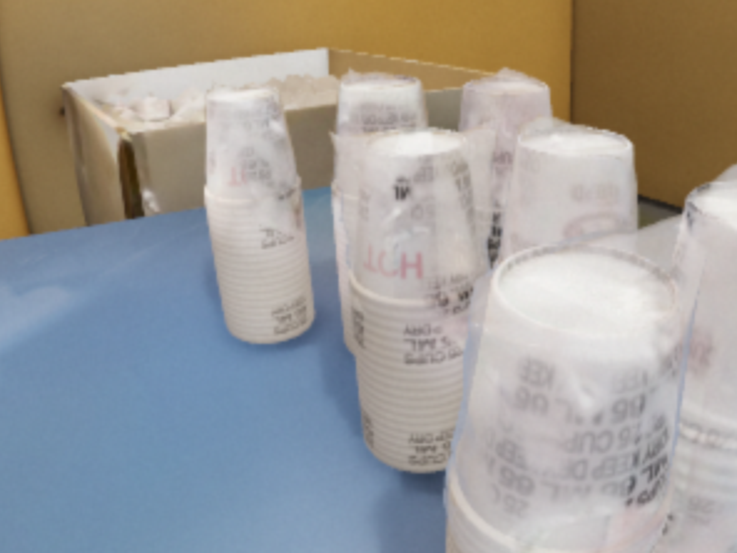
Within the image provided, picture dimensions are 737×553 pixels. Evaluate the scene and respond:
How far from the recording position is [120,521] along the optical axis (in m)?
0.248

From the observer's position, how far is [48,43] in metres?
0.896

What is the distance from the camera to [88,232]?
0.528 m

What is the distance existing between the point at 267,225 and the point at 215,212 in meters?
0.030

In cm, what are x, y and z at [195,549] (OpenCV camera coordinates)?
(-7.0, 11.4, 23.7)

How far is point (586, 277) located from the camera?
12.7 cm

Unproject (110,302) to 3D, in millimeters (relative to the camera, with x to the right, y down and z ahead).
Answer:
(-180, 24, 418)

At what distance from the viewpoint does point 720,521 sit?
0.444 ft

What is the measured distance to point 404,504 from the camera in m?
0.257

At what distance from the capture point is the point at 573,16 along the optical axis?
3.979 ft

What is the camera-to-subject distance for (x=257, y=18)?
3.303 ft

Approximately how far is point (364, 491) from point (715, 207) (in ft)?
0.622

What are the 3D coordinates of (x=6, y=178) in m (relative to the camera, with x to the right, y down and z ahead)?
(-0.633, -0.143, 0.965)

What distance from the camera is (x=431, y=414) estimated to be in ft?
0.835
